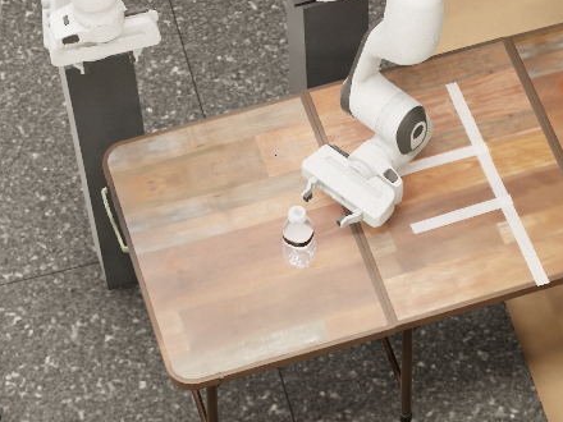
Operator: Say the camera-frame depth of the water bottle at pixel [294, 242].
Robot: Approximately 410 cm.
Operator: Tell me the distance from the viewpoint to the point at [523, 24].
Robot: Approximately 540 cm.
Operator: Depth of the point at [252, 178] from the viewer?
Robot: Approximately 430 cm.
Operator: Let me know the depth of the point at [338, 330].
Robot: Approximately 409 cm.
